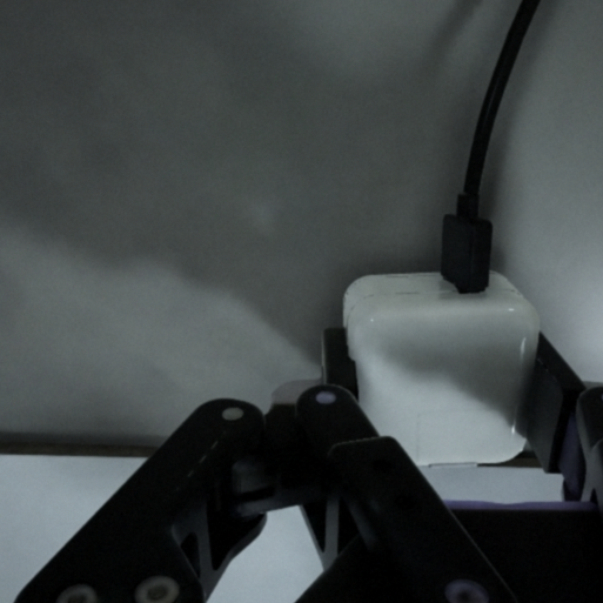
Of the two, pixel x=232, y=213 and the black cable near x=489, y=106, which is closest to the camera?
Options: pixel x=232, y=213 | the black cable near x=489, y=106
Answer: the black cable near x=489, y=106
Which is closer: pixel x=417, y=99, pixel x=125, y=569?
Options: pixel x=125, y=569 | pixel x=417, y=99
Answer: pixel x=125, y=569
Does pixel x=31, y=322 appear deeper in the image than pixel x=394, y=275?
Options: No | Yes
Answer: Yes
